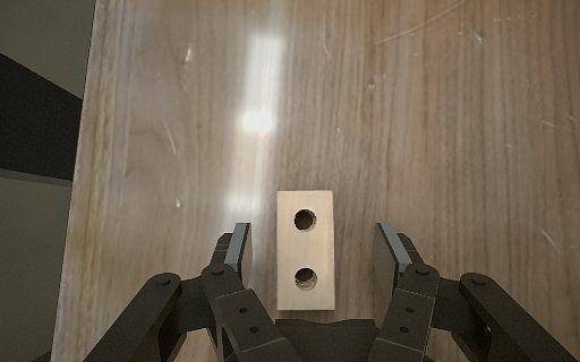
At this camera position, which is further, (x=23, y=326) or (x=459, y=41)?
(x=23, y=326)

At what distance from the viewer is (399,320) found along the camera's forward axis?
115 millimetres

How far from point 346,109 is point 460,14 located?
9.4 cm

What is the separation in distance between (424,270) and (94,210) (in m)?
0.189

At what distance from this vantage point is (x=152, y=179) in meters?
0.240

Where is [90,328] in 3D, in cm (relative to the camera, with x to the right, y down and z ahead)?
(-11.5, 8.5, 23.2)

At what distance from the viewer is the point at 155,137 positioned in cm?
24.3

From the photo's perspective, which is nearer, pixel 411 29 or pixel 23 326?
pixel 411 29

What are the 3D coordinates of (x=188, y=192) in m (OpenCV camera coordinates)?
(-0.060, 0.007, 0.240)

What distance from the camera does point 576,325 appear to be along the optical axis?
0.764 feet

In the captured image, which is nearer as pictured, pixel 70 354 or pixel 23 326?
pixel 70 354

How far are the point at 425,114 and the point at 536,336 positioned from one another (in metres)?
0.154

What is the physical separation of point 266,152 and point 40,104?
485 millimetres

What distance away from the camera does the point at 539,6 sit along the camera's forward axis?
0.251m

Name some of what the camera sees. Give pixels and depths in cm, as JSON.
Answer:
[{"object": "wooden block", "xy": [320, 290], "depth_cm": 20.4}]

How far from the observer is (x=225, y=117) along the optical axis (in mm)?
244

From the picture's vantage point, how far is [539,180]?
24.1cm

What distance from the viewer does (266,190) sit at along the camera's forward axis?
240 millimetres
